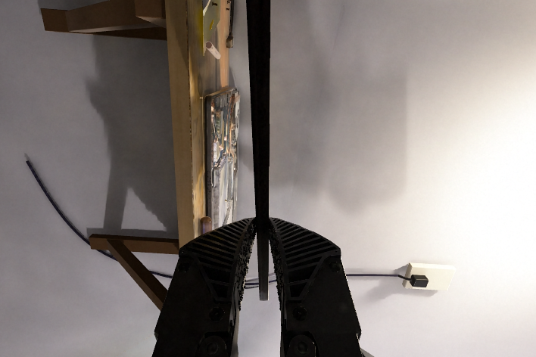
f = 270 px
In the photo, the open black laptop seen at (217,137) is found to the left of the gripper.
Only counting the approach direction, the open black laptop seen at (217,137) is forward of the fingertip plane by 8.4 inches.
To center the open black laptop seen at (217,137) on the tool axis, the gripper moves 2.4 inches left and 1.5 inches down.
